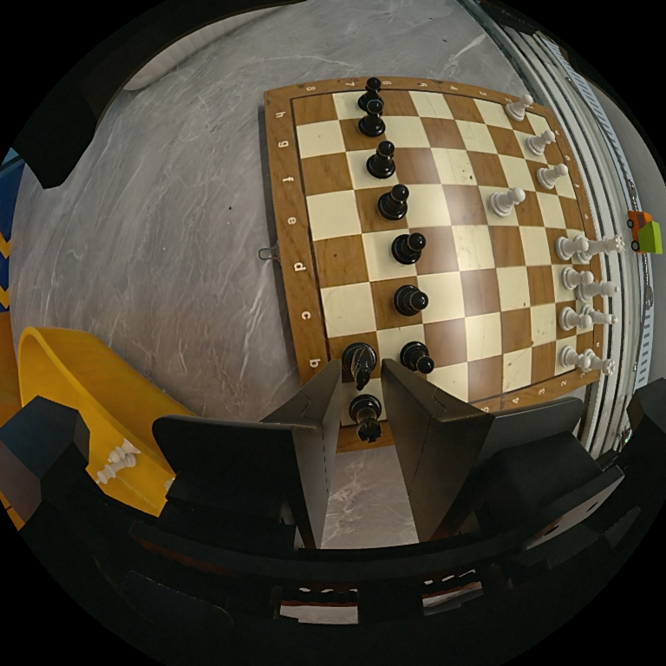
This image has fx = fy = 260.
What's the front-to-back distance from pixel 323,391 to the black pawn at pixel 414,304, relative to the camera?
(1) 3.1 cm
(2) 1.4 cm
(3) 6.7 cm
1
Say the depth of the white pawn at pixel 567,273.
(1) 7.0 cm
(2) 19.3 cm
(3) 11.6 cm
(4) 32.0 cm
3
Tell me which of pixel 91,225 and pixel 363,87 is more distant from the lens.
(1) pixel 363,87
(2) pixel 91,225
2
